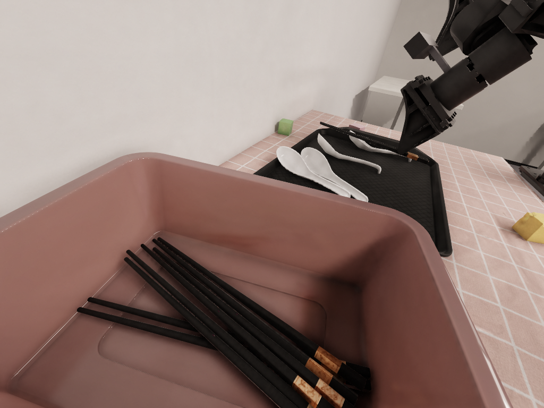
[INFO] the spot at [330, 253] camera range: 25.1 cm
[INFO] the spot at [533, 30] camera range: 30.3 cm
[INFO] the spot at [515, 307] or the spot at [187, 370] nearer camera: the spot at [187, 370]
